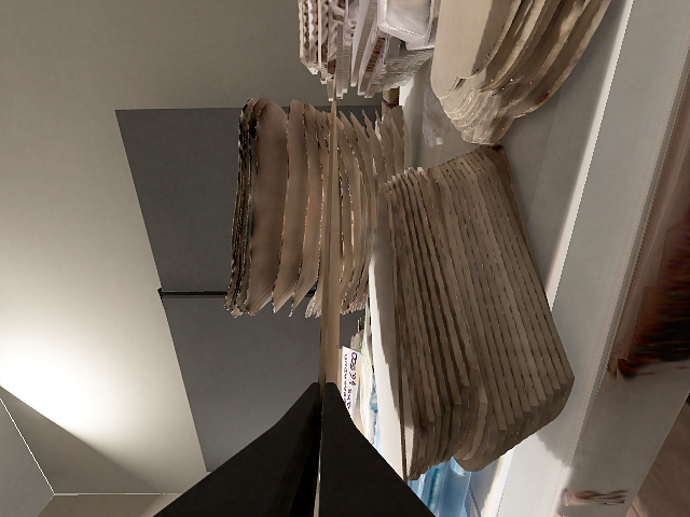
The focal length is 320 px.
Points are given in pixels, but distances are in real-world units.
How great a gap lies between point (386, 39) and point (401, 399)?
43.5cm

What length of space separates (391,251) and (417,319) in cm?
4.5

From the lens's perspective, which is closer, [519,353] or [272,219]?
[519,353]

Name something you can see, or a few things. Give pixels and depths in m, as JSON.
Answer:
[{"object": "handwritten price sign", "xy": [352, 372], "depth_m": 0.488}]

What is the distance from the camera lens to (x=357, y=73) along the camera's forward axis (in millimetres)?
596

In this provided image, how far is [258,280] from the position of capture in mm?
532

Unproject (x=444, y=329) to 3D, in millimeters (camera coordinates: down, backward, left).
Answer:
(39, -178, -56)

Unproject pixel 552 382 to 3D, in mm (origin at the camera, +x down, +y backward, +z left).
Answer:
(67, -171, -111)

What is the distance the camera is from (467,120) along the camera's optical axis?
26.5 centimetres

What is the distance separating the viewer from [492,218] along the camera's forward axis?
0.23 meters

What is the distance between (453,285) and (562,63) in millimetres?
135

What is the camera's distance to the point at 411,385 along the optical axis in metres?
0.16

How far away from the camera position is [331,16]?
0.42 metres

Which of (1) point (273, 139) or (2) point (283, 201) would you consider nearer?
(1) point (273, 139)

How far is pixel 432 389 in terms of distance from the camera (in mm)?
159

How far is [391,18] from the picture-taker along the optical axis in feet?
0.96

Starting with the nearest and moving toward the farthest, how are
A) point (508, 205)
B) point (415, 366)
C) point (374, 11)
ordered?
point (415, 366) < point (508, 205) < point (374, 11)

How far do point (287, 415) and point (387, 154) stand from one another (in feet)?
1.69
